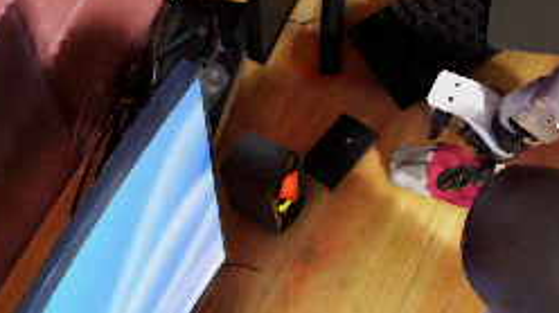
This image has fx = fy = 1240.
Question: Could you check which is nearer to the camera, the small black speaker at (x=267, y=190) or the curved monitor at (x=145, y=251)?
[A] the small black speaker
[B] the curved monitor
Answer: [B]

Question: Could you check which is nearer to the camera, the keyboard at (x=445, y=12) or the surface at (x=476, y=219)?
[A] the surface at (x=476, y=219)
[B] the keyboard at (x=445, y=12)
Answer: [A]

Question: Could you check which is nearer to the camera, the surface at (x=555, y=127) or the surface at (x=165, y=52)?
[A] the surface at (x=165, y=52)
[B] the surface at (x=555, y=127)
Answer: [B]

Question: Could you check which is nearer to the camera, the surface at (x=208, y=244) or the surface at (x=544, y=300)?
[A] the surface at (x=208, y=244)
[B] the surface at (x=544, y=300)
Answer: [B]

Question: Could you check which is nearer to the camera, the surface at (x=231, y=170) or the surface at (x=215, y=1)?
[A] the surface at (x=215, y=1)
[B] the surface at (x=231, y=170)
Answer: [B]

Question: Checking: how far is the keyboard at (x=445, y=12) from the curved monitor at (x=145, y=251)?
[A] 0.37 m
[B] 0.63 m
Answer: [B]

Question: Determine the distance from the small black speaker at (x=267, y=190) to the surface at (x=555, y=127).
[A] 0.19 m
[B] 0.11 m
[C] 0.33 m
Answer: [C]

